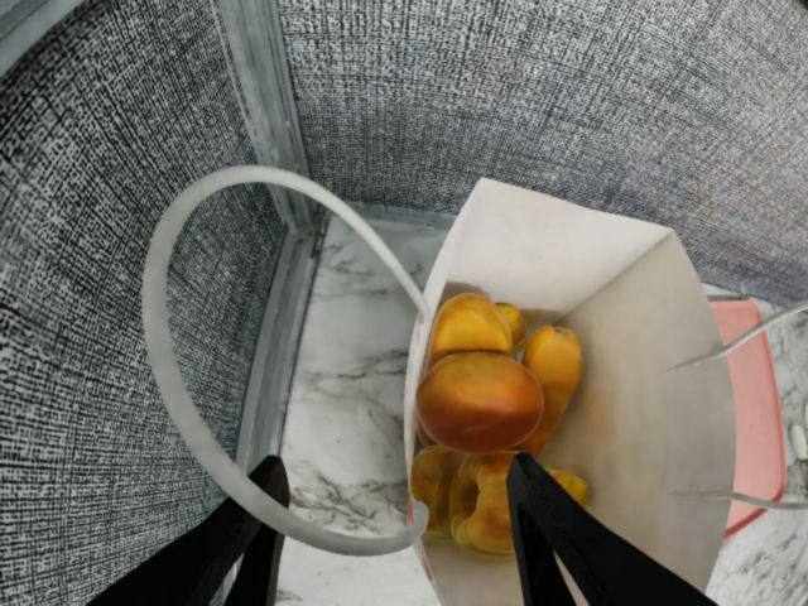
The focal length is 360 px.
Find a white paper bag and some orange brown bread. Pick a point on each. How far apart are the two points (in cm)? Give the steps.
White paper bag: pixel (667, 480), depth ≈ 15.3 cm
Orange brown bread: pixel (479, 418), depth ≈ 22.4 cm
Gap across the image ≈ 10.8 cm
Depth gap = 22.4 − 15.3 = 7.1 cm
Straight-line distance = √(gap across the image² + depth gap²) = √(10.8² + 7.1²) = 12.9 cm
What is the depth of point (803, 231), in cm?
33.9
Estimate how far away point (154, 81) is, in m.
0.17
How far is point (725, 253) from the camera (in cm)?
45.0
